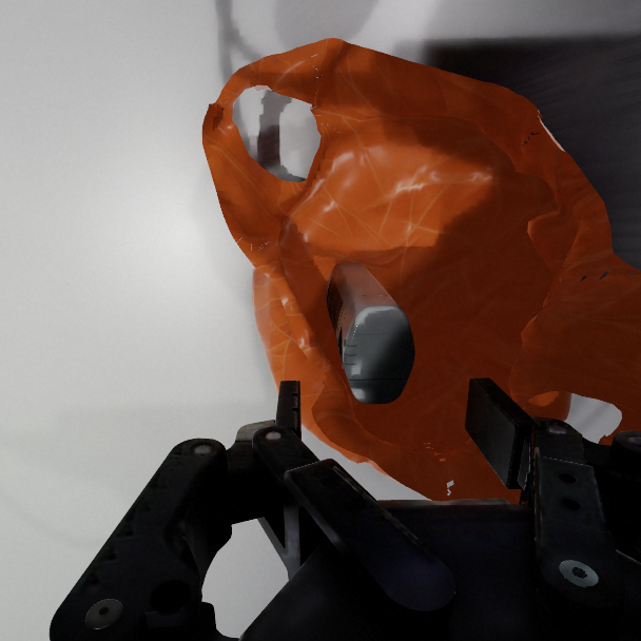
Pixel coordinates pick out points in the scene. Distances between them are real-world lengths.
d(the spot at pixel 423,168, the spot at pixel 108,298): 21.9 cm
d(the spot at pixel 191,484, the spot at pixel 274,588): 34.3 cm
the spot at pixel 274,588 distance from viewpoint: 37.7 cm
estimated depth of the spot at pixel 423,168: 27.7 cm
